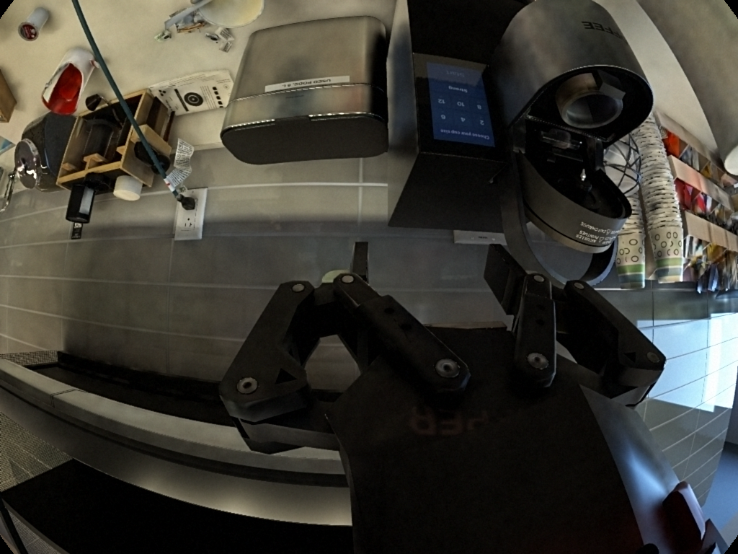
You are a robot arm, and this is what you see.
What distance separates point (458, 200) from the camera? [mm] 338 millimeters
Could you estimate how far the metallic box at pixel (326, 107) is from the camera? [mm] 352 millimeters
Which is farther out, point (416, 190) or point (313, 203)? point (313, 203)
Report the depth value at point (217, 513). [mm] 482 millimeters
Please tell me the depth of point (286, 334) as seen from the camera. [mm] 91 millimeters
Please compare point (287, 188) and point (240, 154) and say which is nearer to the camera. point (240, 154)
